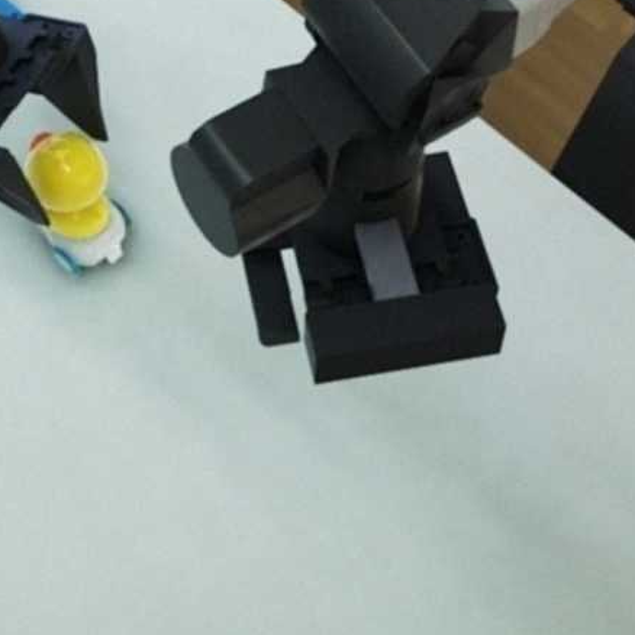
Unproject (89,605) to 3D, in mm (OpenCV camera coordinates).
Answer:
(-147, 185, 951)

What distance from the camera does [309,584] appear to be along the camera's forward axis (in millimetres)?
969

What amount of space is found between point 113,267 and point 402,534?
26.9cm

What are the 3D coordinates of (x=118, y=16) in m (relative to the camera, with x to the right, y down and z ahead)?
(-0.150, -0.227, 1.096)

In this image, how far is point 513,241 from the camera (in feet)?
3.491

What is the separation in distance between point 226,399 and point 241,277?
89 millimetres

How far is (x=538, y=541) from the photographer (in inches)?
39.11

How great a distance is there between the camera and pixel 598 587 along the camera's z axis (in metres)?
0.987

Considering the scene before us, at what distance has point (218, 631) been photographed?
0.954 meters

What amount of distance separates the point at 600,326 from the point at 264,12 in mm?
342

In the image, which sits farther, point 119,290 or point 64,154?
point 119,290

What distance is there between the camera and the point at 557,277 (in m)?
1.058

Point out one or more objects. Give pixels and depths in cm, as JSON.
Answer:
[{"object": "yellow duck toy", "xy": [77, 187], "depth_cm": 93.1}]

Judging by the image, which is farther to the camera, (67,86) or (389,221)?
(67,86)

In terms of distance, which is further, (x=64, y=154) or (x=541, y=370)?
(x=541, y=370)

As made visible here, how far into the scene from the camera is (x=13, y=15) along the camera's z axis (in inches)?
42.58

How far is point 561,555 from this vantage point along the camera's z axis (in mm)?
992

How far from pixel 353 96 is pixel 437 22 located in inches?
2.47
